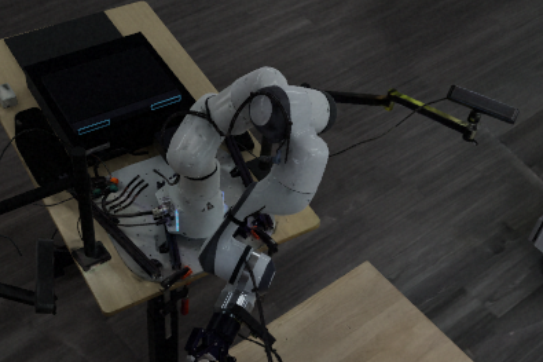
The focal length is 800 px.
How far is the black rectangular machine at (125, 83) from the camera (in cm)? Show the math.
Actual size ≈ 35.8 cm
Opposite edges: (57, 106), (163, 71)
Size in pixels = √((163 - 57)² + (106 - 71)²) = 112 px
Distance = focal length · actual size / size in pixels = 800 · 35.8 / 112 = 255.7 cm
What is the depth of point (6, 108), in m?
2.58
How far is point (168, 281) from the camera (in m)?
2.13
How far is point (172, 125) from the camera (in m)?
2.50
